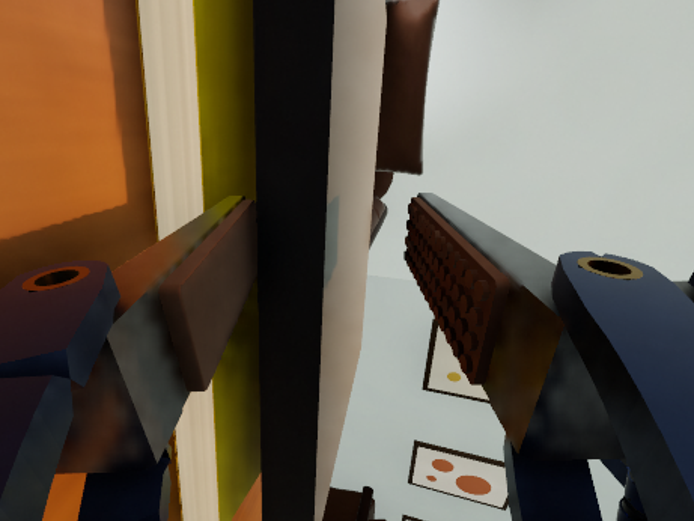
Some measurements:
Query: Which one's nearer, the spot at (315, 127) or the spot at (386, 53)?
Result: the spot at (315, 127)
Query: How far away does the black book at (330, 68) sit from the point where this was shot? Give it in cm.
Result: roughly 7.7 cm
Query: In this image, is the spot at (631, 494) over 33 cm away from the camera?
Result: yep
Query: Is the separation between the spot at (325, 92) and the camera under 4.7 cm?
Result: nope
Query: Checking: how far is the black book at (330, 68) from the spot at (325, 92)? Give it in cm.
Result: roughly 0.5 cm
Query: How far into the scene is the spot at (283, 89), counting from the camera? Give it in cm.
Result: roughly 7.9 cm
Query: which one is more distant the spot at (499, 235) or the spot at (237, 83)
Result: the spot at (237, 83)
